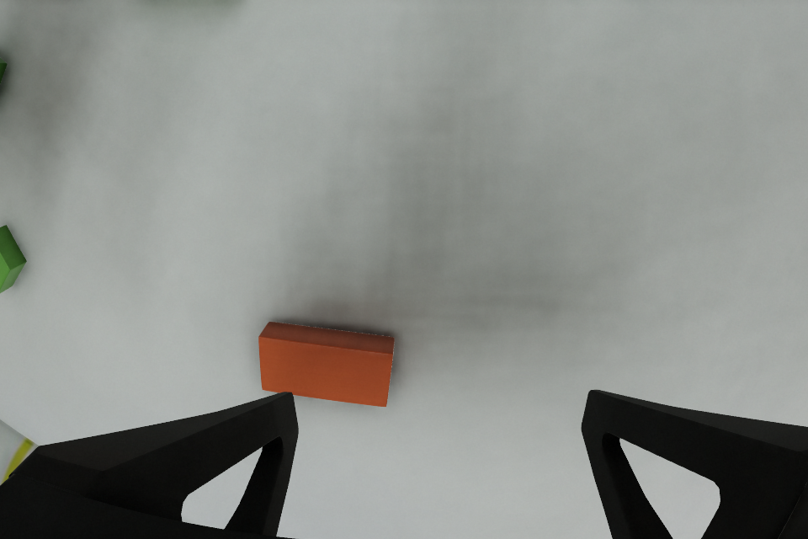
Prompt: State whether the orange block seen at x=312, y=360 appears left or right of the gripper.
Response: Left.

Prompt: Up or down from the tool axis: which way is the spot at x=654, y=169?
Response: For pointing at the spot at x=654, y=169, the required vertical shift in the tool frame is up.

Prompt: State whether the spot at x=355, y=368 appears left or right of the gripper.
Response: Left.

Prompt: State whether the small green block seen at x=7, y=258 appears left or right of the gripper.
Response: Left.

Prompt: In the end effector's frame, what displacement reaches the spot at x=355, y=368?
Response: It's 3.3 centimetres left, 1.3 centimetres down and 5.5 centimetres forward in the gripper's frame.

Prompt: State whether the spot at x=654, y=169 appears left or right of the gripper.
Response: Right.

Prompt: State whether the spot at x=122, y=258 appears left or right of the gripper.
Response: Left.

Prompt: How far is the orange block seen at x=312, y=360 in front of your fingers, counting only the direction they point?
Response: Around 5.5 centimetres forward.

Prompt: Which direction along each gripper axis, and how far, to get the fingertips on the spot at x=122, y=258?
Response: In the gripper's own frame, the offset from the fingertips to the spot at x=122, y=258 is 15.1 centimetres left, 3.7 centimetres up and 6.5 centimetres forward.

